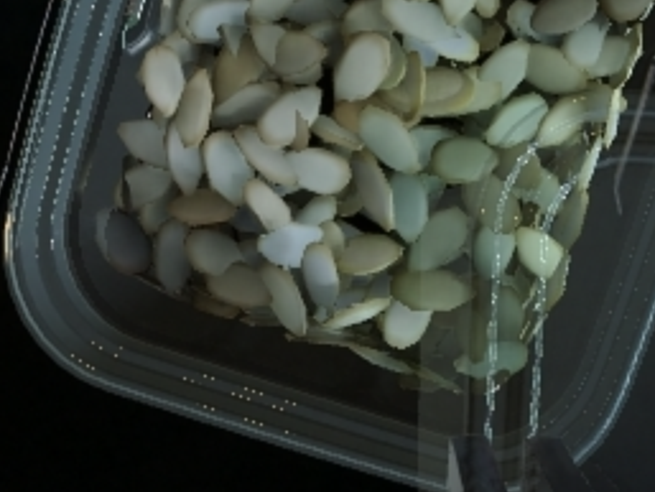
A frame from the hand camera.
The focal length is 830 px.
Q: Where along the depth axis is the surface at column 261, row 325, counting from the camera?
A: That's 20.2 cm.
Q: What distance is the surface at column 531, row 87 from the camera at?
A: 19.7 cm or so.
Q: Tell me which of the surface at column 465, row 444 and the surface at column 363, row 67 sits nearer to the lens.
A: That's the surface at column 465, row 444.
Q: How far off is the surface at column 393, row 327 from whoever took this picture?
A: That's 19.7 cm.
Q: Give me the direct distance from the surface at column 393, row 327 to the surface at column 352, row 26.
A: roughly 7.1 cm
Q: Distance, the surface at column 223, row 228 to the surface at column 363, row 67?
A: approx 5.5 cm
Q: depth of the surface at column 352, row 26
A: Roughly 18.7 cm from the viewpoint.
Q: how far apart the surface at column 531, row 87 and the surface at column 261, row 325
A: About 8.8 cm.
